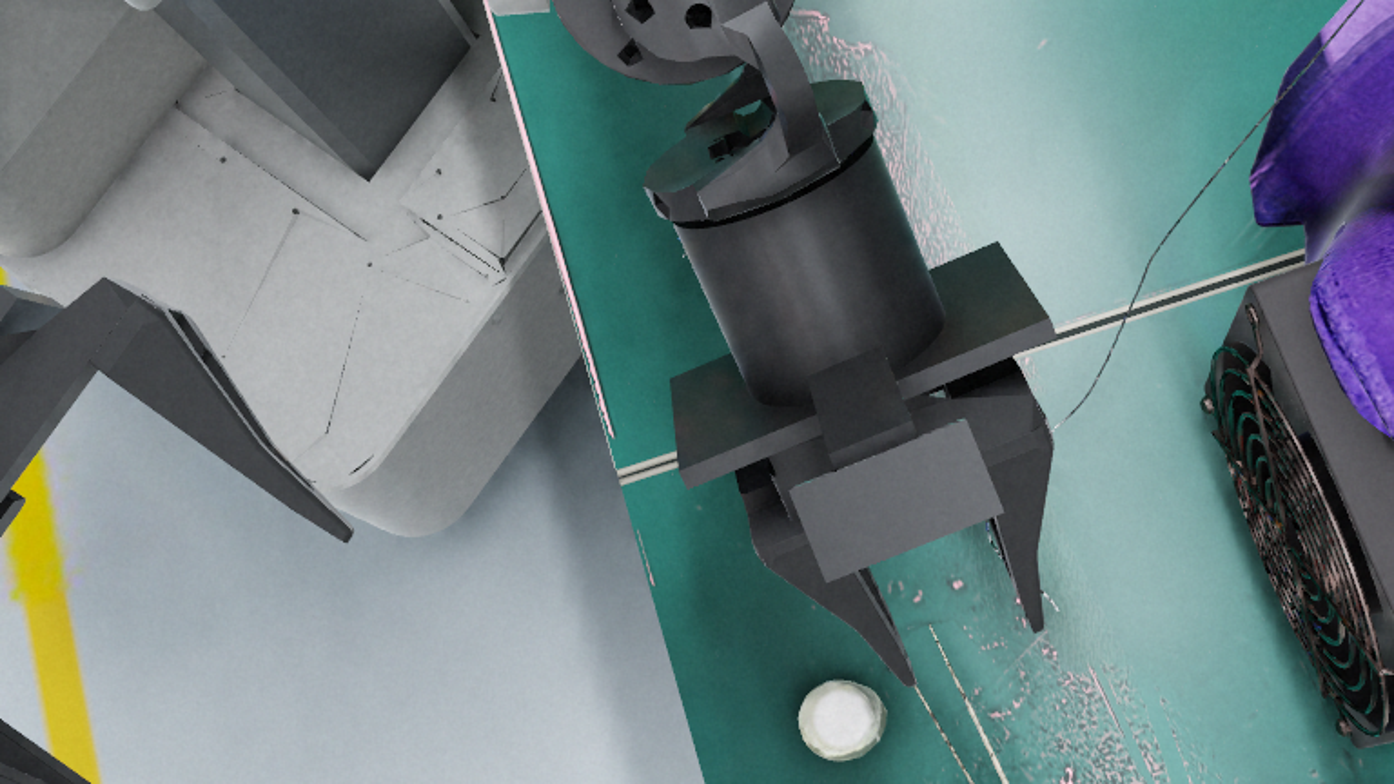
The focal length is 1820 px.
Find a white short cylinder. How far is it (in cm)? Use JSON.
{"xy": [852, 723], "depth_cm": 56.2}
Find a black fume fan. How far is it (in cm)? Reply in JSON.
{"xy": [1322, 534], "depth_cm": 47.0}
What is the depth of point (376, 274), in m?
1.174
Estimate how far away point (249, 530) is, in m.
1.414
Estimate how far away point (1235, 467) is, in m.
0.541
